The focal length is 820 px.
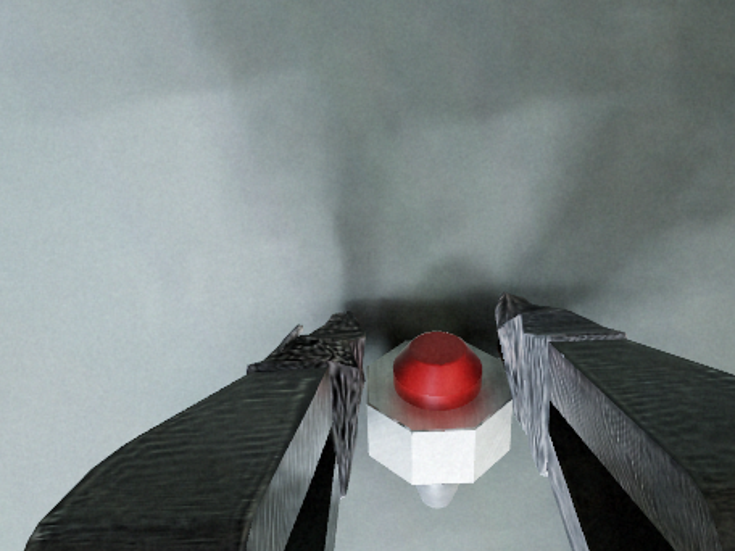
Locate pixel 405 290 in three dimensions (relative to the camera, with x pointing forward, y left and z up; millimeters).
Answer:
(146, -7, -2)

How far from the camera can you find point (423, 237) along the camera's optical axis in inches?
5.54

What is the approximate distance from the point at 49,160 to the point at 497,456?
88 millimetres

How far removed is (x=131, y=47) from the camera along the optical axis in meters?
0.123

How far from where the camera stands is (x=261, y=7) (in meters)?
0.120

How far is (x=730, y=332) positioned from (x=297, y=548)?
0.292 feet

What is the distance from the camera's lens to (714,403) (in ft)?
0.291

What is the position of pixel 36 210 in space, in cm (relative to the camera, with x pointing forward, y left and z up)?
(13.8, 5.5, 1.1)

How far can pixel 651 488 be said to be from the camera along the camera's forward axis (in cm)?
8.3

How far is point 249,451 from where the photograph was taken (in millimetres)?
89

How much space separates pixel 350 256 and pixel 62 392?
0.061 meters

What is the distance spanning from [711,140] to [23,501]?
0.486 feet

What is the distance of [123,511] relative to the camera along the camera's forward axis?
0.253 feet

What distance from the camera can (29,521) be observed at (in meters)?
0.175

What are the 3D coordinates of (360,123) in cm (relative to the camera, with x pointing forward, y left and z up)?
(13.0, 0.1, 2.5)

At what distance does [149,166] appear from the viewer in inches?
5.26

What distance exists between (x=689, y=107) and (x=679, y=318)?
0.135 ft
